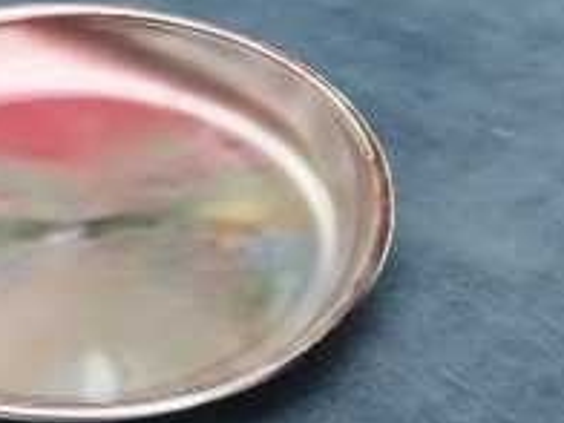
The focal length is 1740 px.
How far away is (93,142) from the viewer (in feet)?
1.261

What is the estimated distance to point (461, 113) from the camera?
15.90 inches

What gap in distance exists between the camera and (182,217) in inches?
14.38

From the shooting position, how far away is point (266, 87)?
39.2 centimetres

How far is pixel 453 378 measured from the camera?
33.3 centimetres

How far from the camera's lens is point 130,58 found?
0.402 m

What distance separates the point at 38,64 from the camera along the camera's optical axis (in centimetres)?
40.0

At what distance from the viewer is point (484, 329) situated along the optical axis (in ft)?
1.131

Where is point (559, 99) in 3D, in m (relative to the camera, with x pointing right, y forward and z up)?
(0.066, 0.411, 0.027)
